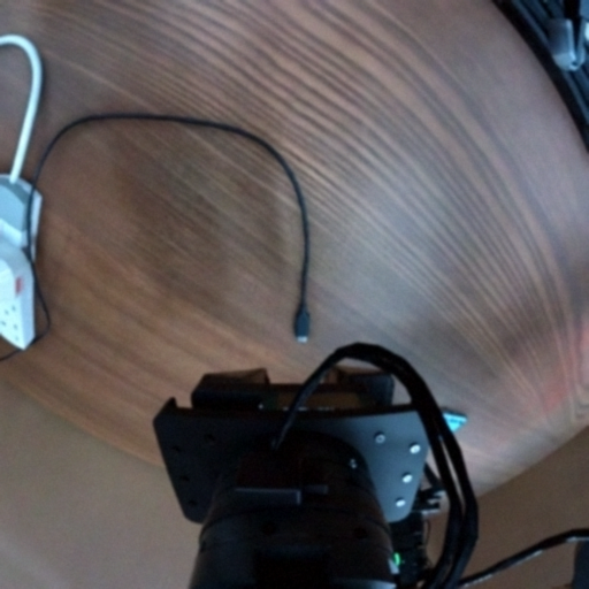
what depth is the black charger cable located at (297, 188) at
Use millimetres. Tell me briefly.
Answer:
189 millimetres.
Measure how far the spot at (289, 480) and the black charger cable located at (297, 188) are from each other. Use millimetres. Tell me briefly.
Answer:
Approximately 172 millimetres.
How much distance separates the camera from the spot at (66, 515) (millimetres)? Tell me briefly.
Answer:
It's roughly 269 millimetres from the lens.
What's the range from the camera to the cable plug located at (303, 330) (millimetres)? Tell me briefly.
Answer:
Looks like 252 millimetres.
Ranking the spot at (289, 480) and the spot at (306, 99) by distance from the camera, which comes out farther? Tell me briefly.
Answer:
The spot at (306, 99) is farther.
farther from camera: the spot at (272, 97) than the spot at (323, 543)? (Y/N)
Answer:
Y
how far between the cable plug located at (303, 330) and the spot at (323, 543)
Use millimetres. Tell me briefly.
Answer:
They're about 205 millimetres apart.
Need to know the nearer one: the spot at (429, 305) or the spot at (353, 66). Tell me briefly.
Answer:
It looks like the spot at (353, 66) is nearer.
